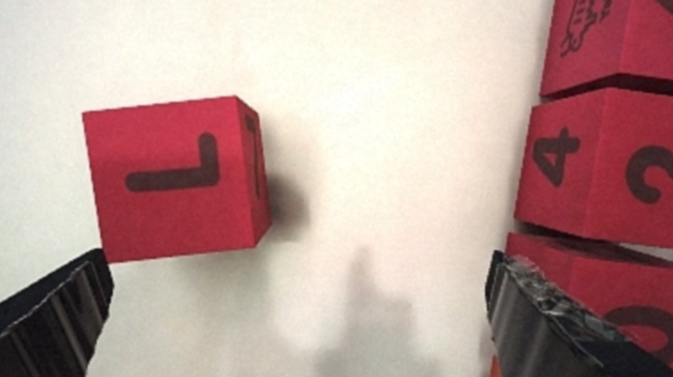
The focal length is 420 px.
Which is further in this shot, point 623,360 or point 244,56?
point 244,56

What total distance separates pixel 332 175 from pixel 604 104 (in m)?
0.102

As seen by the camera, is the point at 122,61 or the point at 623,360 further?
the point at 122,61

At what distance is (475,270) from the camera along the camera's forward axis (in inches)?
7.54

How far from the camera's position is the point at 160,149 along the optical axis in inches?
5.26

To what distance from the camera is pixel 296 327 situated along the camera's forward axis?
190 millimetres

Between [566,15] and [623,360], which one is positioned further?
[566,15]

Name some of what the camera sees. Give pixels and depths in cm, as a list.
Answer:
- red letter block (161, 195): 13.5 cm

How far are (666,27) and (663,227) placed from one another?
0.211 feet

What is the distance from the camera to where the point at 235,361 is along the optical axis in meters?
0.190

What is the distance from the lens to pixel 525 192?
0.183 m

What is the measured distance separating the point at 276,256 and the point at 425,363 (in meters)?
0.084

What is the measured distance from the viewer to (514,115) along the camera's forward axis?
0.617 ft

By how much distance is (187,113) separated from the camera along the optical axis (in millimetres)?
133

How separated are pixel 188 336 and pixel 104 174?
0.296ft

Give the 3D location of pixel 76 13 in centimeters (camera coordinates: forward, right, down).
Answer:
(17.8, -11.0, -7.4)

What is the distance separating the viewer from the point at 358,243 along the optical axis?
0.189 meters

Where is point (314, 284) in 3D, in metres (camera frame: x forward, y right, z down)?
(0.189, -0.010, 0.043)
